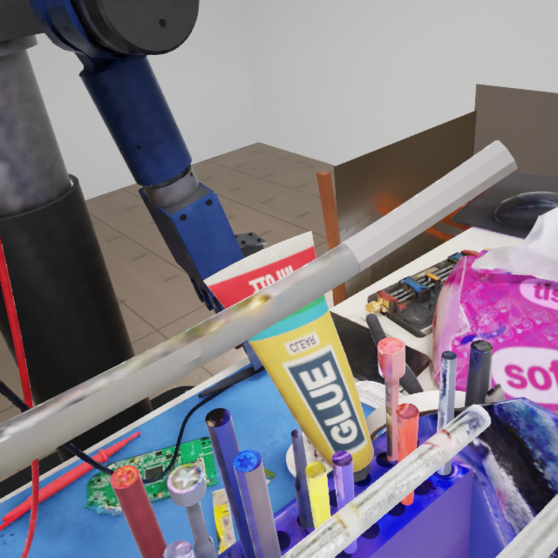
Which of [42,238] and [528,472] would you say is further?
[42,238]

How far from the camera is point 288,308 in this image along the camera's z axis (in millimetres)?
137

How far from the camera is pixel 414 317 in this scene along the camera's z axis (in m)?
0.614

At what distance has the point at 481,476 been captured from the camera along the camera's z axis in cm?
33.9

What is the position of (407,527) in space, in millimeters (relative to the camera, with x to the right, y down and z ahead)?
(74, 143, 315)

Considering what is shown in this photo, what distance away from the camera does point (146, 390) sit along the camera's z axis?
0.386ft

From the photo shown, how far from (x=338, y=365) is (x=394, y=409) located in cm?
4.8

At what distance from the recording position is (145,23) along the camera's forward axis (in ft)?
0.972

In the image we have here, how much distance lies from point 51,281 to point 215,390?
0.271 metres

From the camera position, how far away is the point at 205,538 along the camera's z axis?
10.40 inches

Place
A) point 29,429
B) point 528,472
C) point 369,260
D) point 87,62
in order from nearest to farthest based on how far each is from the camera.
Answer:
point 29,429 < point 369,260 < point 528,472 < point 87,62

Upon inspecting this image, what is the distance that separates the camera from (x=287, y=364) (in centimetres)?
29.6

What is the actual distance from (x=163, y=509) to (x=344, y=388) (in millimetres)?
226

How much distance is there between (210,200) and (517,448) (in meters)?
0.266

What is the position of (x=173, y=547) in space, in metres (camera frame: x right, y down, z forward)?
(-0.042, 0.109, 0.222)

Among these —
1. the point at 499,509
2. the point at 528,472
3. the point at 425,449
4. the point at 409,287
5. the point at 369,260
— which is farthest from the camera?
the point at 409,287

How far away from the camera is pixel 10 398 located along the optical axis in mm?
241

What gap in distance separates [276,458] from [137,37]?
13.69 inches

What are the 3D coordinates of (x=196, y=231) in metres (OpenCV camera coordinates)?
(-0.064, -0.037, 0.424)

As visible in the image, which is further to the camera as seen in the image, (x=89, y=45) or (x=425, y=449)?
(x=89, y=45)

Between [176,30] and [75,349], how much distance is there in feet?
1.719

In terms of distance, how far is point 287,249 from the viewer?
0.280 m

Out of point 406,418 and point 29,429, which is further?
point 406,418
